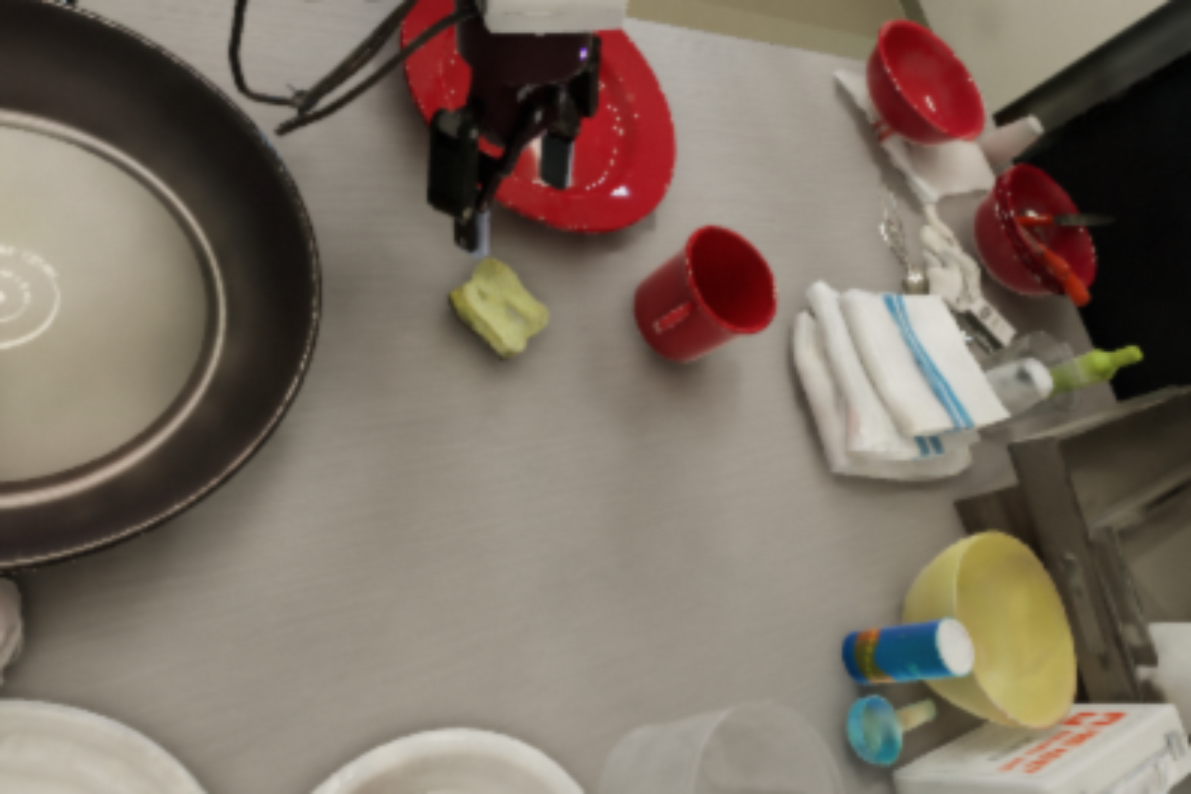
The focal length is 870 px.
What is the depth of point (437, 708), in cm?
51.2
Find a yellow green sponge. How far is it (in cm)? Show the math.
Position in the image: (503, 323)
Endpoints: (469, 279), (528, 339)
Size in pixels = sqrt((528 - 469)^2 + (339 - 279)^2) = 84 px
Actual size: about 6.0 cm
Distance = focal length * actual size / size in pixels = 870 * 6.0 / 84 = 62.1 cm
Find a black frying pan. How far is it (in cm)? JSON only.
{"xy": [46, 266], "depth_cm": 48.0}
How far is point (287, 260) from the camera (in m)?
0.52
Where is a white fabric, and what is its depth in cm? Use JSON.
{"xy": [951, 287], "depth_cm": 93.9}
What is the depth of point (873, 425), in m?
0.75
